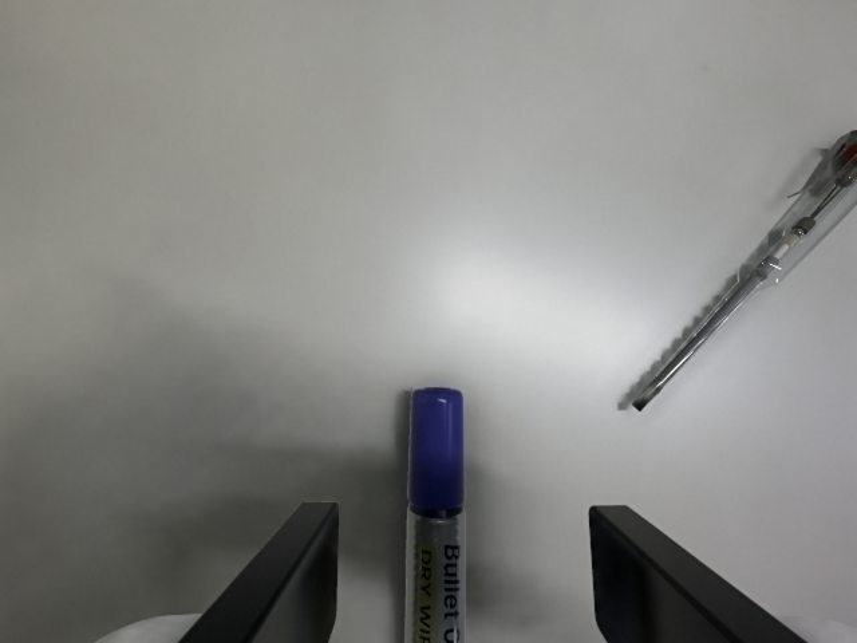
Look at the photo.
What do the fingertips have to move, sideways, up/down and forward/back, to reach the small clear screwdriver?
A) left: 123 millimeters; down: 83 millimeters; forward: 43 millimeters B) right: 123 millimeters; up: 83 millimeters; forward: 43 millimeters C) right: 123 millimeters; down: 83 millimeters; forward: 43 millimeters D) left: 123 millimeters; up: 83 millimeters; forward: 43 millimeters
Answer:
B)
How far forward of the tool tip is the spot at (386, 351), along the tool axis?
A) 27 millimeters B) 126 millimeters C) 58 millimeters
Answer:
C)
From the wrist camera, does the spot at (386, 351) show up left or right of the gripper?
A) right B) left
Answer:
B)
For a student exercise: find the displacement, in the gripper frame, from the fingertips to the spot at (852, 24).
A) left: 168 millimeters; down: 176 millimeters; forward: 58 millimeters B) right: 168 millimeters; down: 176 millimeters; forward: 58 millimeters C) right: 168 millimeters; up: 176 millimeters; forward: 58 millimeters D) left: 168 millimeters; up: 176 millimeters; forward: 58 millimeters
Answer:
C)
What's the offset between my fingertips and the spot at (537, 119), per axis of my own frame?
A) right: 37 millimeters; up: 134 millimeters; forward: 58 millimeters B) left: 37 millimeters; down: 134 millimeters; forward: 58 millimeters C) left: 37 millimeters; up: 134 millimeters; forward: 58 millimeters D) right: 37 millimeters; down: 134 millimeters; forward: 58 millimeters
Answer:
A)
Need the vertical delta between the gripper's pointing axis and the spot at (386, 351) in end-effector coordinates.
A) up: 42 millimeters B) down: 42 millimeters
Answer:
A)
